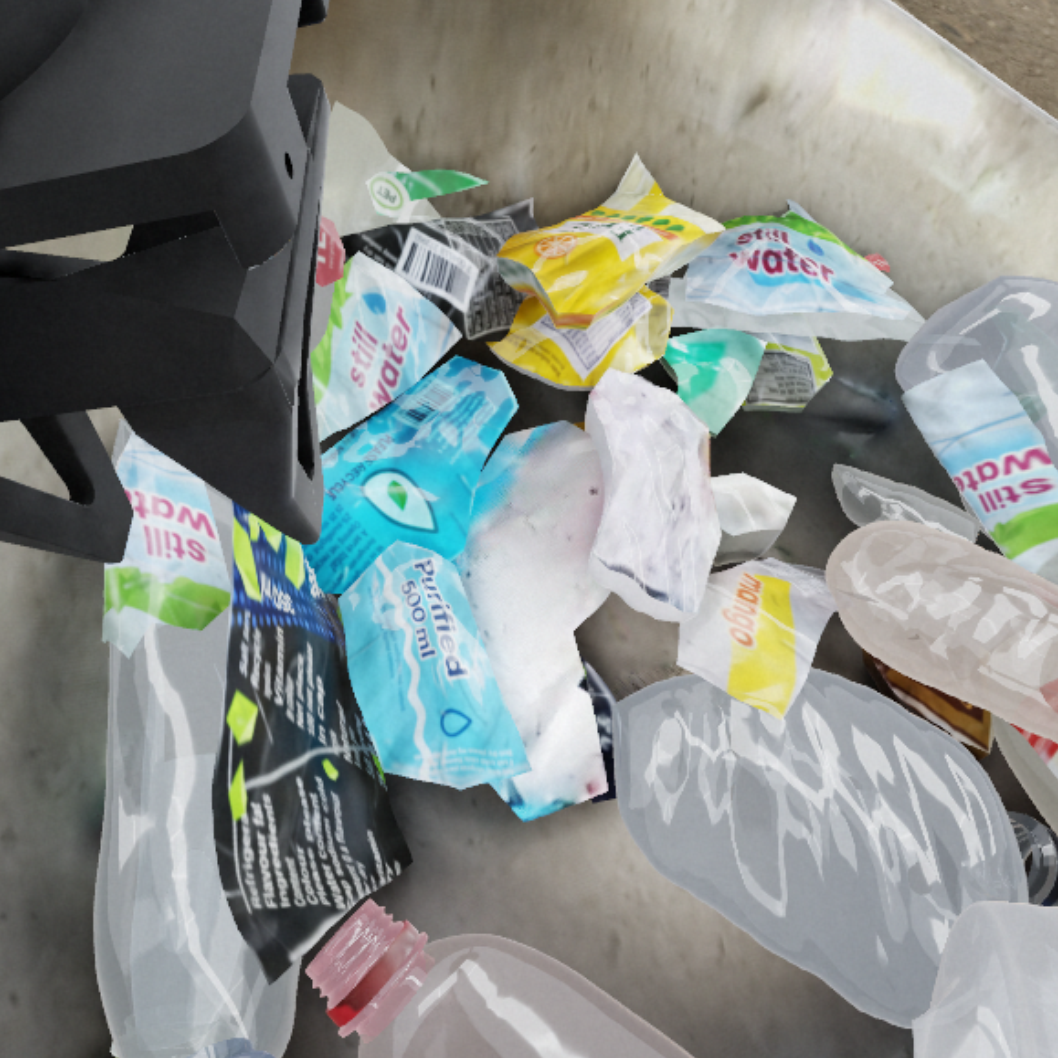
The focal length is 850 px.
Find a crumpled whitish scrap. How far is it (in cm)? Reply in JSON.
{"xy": [634, 547], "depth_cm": 27.4}
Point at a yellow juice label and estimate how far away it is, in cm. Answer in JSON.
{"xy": [631, 253], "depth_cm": 29.3}
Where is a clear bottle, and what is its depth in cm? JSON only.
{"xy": [1046, 642], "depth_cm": 26.3}
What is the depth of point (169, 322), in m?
0.09
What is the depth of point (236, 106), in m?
0.07
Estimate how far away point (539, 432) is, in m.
0.30
